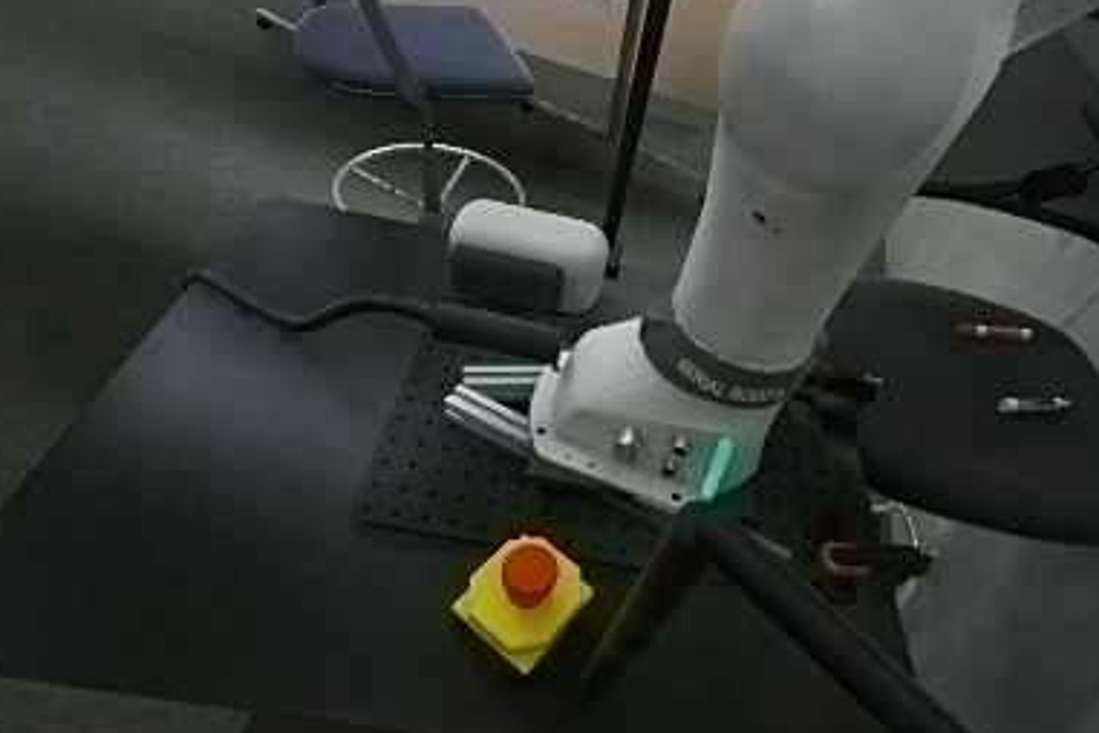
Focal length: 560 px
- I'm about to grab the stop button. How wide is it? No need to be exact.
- 8cm
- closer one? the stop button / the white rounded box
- the stop button
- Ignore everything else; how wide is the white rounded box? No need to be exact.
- 11cm
